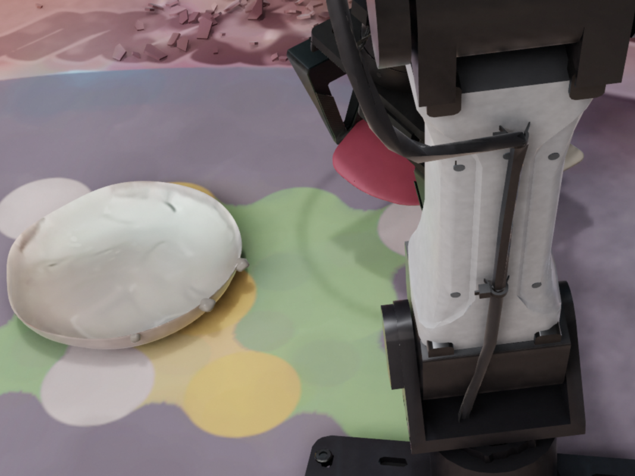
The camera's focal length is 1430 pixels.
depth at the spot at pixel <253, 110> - 106 centimeters.
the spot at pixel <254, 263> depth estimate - 92 centimeters.
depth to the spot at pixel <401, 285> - 89 centimeters.
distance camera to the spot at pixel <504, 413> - 67 centimeters.
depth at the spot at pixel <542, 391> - 68 centimeters.
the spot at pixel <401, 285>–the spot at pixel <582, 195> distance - 14 centimeters.
